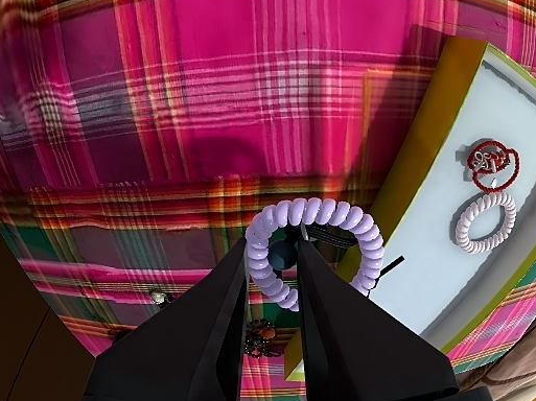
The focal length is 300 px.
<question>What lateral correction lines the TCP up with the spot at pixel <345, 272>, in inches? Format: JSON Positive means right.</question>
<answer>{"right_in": 1.8}</answer>
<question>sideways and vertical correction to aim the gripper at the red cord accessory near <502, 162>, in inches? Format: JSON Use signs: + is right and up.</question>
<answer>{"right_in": 5.4, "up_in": 0.8}</answer>
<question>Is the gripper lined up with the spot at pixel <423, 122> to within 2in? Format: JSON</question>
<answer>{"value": false}</answer>
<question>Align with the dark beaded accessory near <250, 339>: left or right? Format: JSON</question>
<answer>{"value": "left"}</answer>
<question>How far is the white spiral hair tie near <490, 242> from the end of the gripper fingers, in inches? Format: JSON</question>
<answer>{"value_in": 7.2}</answer>
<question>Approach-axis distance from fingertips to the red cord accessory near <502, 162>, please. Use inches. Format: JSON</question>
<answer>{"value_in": 1.7}</answer>
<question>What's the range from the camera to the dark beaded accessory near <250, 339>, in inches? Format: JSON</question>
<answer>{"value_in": 9.0}</answer>
